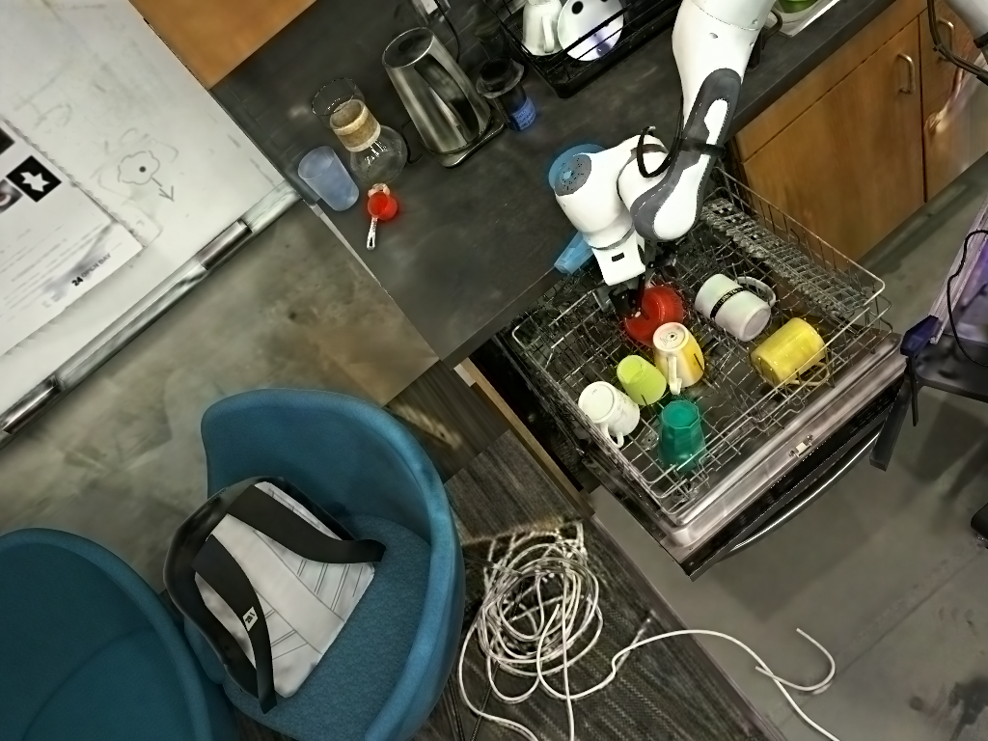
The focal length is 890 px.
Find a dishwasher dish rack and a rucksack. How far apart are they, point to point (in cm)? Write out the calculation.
Dishwasher dish rack: at (714, 365), depth ≈ 170.8 cm
Rucksack: at (284, 545), depth ≈ 177.6 cm
Gap across the image ≈ 91.4 cm
Depth gap = 177.6 - 170.8 = 6.8 cm
Total distance = √(gap across the image² + depth gap²) = √(91.4² + 6.8²) = 91.7 cm
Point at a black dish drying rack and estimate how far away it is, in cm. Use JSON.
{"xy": [574, 72], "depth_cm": 184.5}
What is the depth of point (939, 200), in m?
2.345
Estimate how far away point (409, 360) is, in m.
2.700
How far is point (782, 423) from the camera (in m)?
1.603
